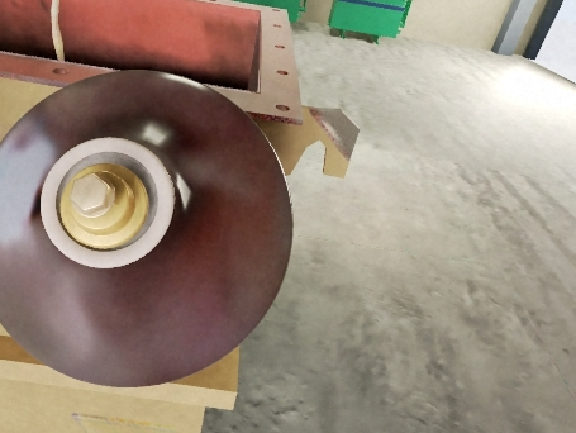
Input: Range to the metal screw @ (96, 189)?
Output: ~11.6 centimeters
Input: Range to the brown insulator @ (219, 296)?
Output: ~17.1 centimeters
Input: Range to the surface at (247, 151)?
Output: ~18.3 centimeters
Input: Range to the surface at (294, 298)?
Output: ~137.9 centimeters
